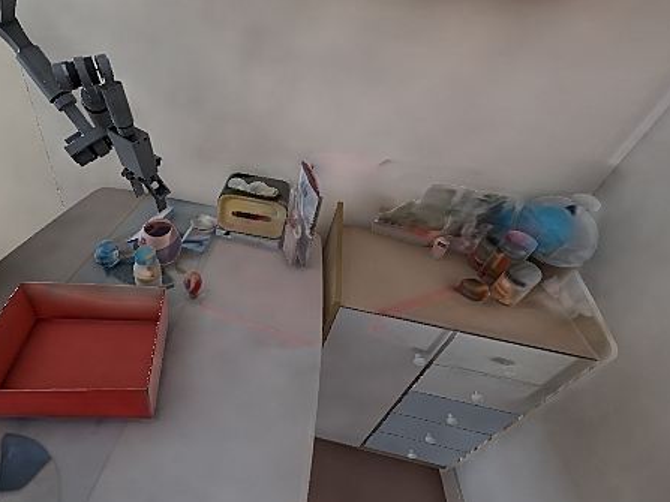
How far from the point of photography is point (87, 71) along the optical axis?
1.488 ft

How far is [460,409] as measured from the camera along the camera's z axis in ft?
3.615

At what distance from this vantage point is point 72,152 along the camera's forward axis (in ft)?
2.073

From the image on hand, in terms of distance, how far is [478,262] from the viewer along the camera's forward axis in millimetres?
1058

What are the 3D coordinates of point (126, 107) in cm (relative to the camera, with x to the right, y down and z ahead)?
(-41.5, -28.3, 53.8)

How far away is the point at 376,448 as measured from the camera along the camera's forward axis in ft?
4.283

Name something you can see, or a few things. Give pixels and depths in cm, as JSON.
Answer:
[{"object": "red open box", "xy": [68, 360], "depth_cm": 51.9}, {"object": "tissue box", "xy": [284, 186], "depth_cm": 91.0}]

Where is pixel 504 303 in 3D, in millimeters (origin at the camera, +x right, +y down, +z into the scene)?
(358, 117, 984)

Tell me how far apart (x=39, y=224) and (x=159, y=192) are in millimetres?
803

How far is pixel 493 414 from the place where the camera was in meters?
1.110

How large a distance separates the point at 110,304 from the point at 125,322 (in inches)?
2.21

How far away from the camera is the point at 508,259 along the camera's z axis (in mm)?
985

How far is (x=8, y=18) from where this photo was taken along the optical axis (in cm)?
52.7
